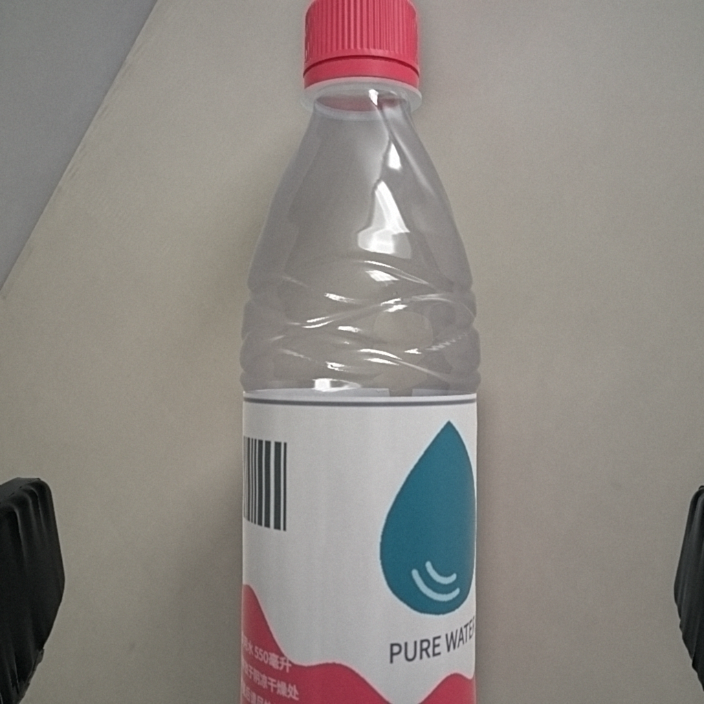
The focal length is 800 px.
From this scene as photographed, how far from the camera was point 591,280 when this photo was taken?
0.713 ft

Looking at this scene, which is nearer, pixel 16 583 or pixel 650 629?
pixel 16 583

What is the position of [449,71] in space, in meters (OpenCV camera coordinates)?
(0.028, -0.082, 0.233)

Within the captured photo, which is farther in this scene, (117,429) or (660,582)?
(117,429)

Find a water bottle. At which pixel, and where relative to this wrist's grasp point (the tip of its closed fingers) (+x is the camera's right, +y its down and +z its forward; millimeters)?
(339,216), offset (-4, -60, 60)

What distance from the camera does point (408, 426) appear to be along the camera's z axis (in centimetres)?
18.4

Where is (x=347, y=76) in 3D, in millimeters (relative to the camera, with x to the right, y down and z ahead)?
(-1, -68, 199)

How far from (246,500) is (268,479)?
0.045ft

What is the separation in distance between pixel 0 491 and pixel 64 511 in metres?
0.190

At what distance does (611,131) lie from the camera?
215mm

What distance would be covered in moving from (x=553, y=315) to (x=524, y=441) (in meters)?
0.036

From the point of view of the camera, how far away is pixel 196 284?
0.269 metres

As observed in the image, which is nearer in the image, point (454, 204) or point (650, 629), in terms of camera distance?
point (650, 629)

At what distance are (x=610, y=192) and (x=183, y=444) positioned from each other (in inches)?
6.17

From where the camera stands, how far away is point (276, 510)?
18.9cm

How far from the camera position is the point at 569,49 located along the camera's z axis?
21.9 cm

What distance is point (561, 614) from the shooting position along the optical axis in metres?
0.221

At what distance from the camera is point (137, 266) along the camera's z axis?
0.915ft
